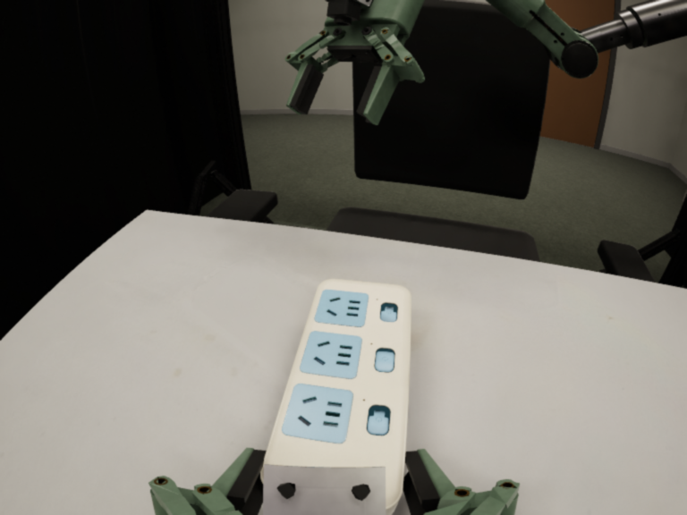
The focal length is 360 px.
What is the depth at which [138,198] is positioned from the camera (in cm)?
142.8

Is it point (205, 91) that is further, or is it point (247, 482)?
point (205, 91)

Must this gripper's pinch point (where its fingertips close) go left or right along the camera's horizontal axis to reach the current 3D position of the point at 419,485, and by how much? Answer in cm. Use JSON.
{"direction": "right", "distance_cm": 3.7}

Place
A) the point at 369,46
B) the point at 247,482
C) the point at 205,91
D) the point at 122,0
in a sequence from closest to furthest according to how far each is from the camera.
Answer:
the point at 247,482, the point at 369,46, the point at 122,0, the point at 205,91

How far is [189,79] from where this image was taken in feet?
4.988

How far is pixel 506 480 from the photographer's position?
0.372 ft

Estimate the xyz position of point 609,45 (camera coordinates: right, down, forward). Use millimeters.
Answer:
(421, -336, 378)

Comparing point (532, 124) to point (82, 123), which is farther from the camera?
point (82, 123)

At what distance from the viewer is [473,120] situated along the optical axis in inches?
27.65

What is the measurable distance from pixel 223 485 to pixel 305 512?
0.083 metres

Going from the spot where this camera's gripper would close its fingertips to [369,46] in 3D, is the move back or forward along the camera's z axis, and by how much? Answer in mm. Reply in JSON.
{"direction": "forward", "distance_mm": 117}

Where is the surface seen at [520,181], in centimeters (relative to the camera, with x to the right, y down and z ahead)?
(41.2, -17.8, 74.5)

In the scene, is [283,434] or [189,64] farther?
[189,64]

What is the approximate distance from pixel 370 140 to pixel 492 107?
0.292m

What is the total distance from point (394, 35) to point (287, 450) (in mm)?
336

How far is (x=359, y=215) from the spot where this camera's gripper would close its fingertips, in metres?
0.695

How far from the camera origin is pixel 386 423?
173mm

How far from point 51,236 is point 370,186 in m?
1.624

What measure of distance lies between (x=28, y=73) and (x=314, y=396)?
53.19 inches

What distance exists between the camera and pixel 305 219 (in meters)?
1.714

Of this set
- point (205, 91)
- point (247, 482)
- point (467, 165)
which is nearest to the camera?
point (247, 482)

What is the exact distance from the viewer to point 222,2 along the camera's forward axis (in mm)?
1079

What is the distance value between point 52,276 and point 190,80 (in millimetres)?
1136

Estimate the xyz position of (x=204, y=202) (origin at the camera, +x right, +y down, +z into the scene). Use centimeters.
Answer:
(-78.6, -31.1, 188.7)

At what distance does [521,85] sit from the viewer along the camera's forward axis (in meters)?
0.622

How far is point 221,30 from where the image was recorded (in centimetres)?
113.2

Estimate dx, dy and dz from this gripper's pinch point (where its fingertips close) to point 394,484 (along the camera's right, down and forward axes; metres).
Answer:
(0.029, -0.005, -0.031)
